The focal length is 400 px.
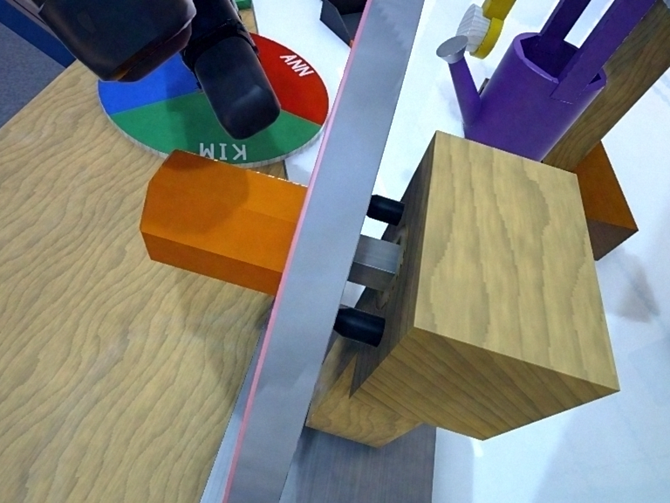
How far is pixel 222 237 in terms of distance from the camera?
77 millimetres

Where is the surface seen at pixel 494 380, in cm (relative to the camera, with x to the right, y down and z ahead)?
(2.6, 2.1, 6.6)

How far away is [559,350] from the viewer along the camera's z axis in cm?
6.2

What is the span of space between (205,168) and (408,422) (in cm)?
10.1

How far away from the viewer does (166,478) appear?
0.523 ft

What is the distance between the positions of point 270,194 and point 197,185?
0.014 m

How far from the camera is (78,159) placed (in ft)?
0.783

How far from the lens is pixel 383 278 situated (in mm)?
86

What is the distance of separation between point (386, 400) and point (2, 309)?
0.190 meters

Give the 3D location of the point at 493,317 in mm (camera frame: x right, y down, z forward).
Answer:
(24, 10, 63)

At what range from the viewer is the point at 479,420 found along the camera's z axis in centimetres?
8.2

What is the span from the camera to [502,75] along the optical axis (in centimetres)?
17.6

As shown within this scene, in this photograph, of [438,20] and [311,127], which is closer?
[311,127]

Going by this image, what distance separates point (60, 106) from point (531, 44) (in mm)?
278

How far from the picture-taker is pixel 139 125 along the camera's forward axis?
0.846ft

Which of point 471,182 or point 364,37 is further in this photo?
point 471,182

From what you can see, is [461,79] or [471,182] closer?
[471,182]
